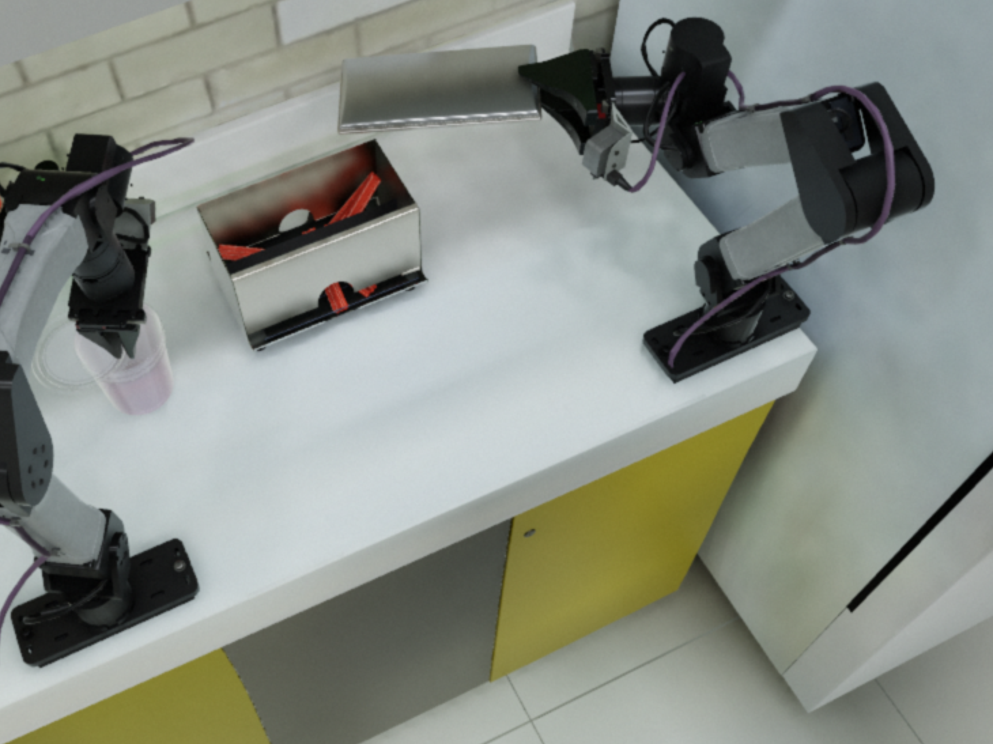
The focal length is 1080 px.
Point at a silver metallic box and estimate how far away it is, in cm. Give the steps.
Position in the image: (385, 98)
Edge pixels: (340, 96), (531, 82)
Apparent size = √((531 - 340)² + (96 - 82)²) = 192 px
Real size ≈ 22.6 cm
Distance = focal length · real size / apparent size = 1080 · 22.6 / 192 = 127.1 cm
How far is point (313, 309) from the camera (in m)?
1.380
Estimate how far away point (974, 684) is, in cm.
196.0
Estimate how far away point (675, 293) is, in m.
1.380
